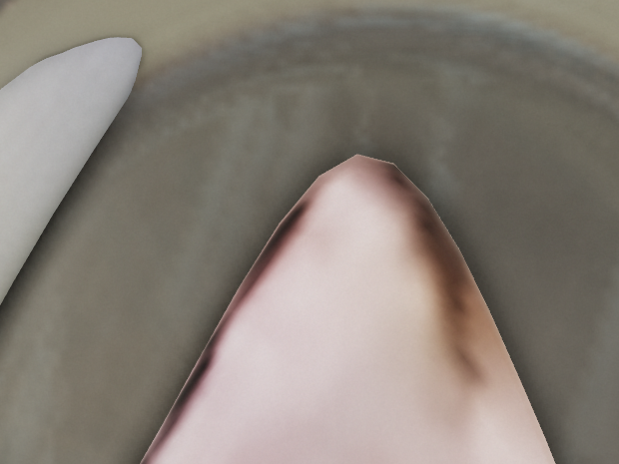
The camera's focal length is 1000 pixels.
Pixel [123, 394] appears at a camera distance of 20.4 centimeters.
Pixel [82, 412] sits 20.3 centimeters from the camera.
Measured point to point, pixel [192, 41] and pixel [562, 430] are 11.1 centimeters apart.
